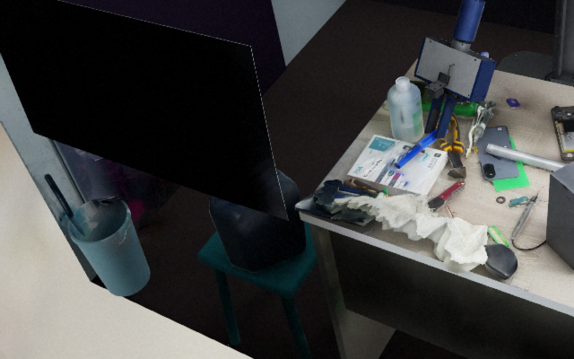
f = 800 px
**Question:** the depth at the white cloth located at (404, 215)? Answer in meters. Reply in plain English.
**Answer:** The depth of the white cloth located at (404, 215) is 1.54 metres.

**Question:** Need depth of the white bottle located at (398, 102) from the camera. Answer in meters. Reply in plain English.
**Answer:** In camera coordinates, the white bottle located at (398, 102) has a depth of 1.70 metres.

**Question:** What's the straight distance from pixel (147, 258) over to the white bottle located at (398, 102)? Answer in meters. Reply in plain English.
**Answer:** Pixel (147, 258) and the white bottle located at (398, 102) are 1.29 metres apart.

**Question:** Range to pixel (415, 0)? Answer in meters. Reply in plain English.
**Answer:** The distance from the camera to pixel (415, 0) comes out to 3.41 metres.

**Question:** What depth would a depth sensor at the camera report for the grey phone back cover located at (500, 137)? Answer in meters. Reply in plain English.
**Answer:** The grey phone back cover located at (500, 137) is at a depth of 1.74 metres.

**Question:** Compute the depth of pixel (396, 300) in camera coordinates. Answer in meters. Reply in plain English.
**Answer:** Pixel (396, 300) appears at a camera distance of 1.80 metres.

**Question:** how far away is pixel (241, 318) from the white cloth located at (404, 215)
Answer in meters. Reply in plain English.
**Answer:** As the crow flies, the white cloth located at (404, 215) to pixel (241, 318) is 1.04 metres.

